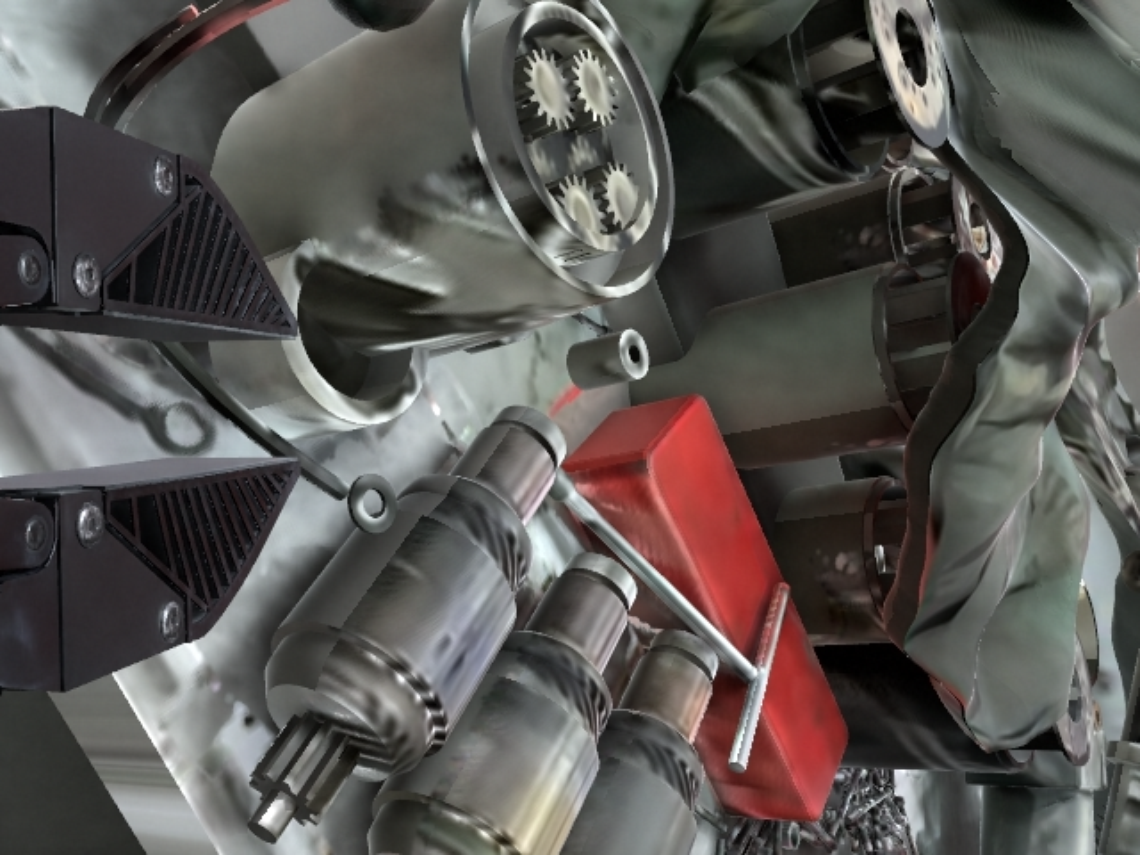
Question: I'd like to know the width of the starter armature at [389, 638]. Use mm. Leave out the unit.
Answer: 55

Question: Estimate how far from the lens the starter armature at [389, 638] is. Use mm. Leave out the unit.
Answer: 290

